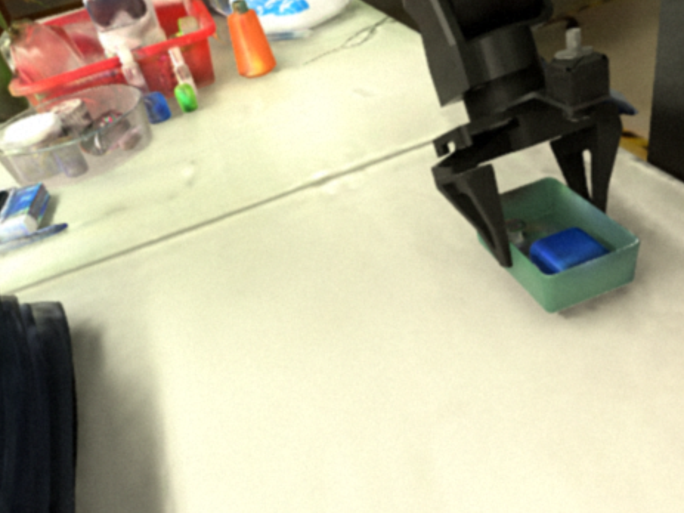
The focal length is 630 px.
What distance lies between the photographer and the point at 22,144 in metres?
0.76

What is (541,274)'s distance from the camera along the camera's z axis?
1.280ft

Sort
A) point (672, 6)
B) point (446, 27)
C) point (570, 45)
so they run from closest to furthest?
point (570, 45)
point (446, 27)
point (672, 6)

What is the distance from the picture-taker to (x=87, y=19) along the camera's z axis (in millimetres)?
1201

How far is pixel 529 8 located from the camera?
1.362ft

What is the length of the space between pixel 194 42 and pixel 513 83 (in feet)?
2.05

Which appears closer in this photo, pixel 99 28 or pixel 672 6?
pixel 672 6

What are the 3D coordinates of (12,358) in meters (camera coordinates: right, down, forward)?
(-0.213, 0.066, 0.409)

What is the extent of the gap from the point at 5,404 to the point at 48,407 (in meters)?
0.04

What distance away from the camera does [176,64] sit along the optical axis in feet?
2.94

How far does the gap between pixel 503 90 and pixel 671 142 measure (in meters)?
0.30

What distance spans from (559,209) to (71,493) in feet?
1.27

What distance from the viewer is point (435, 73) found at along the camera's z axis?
0.44m

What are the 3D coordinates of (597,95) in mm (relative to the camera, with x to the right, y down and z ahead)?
(140, -88, 340)

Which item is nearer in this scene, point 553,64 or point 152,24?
point 553,64

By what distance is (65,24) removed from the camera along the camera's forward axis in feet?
3.82

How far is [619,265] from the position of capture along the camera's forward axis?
39.8 cm

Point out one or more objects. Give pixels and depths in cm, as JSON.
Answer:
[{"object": "small box", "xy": [9, 225], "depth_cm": 67.0}]
